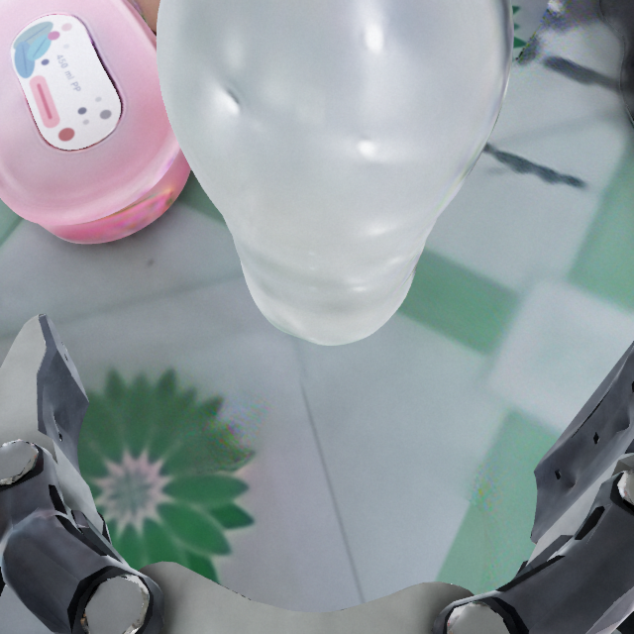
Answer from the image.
Operator: What is the Euclidean distance between pixel (571, 548) and pixel (602, 446), in meters?
Robot: 0.039
Operator: What is the Euclidean distance between pixel (434, 623) and pixel (12, 451), in meters?
Robot: 0.069
Operator: What is the Euclidean distance between pixel (152, 604) and pixel (303, 613), in meters?
Robot: 0.019
Operator: How far does the camera sit from pixel (152, 604), in meters?
Robot: 0.061
Operator: Tell me the distance from the viewpoint to pixel (303, 613). I need it in meters.
Robot: 0.064
Operator: Camera-to-pixel (43, 115) range, in meters?
Robot: 0.263
Operator: How far is pixel (434, 623) from where the picture was taken, in meters?
Robot: 0.063
Operator: Where along the depth axis is pixel (12, 451), counting from the camera, in meters?
Robot: 0.079
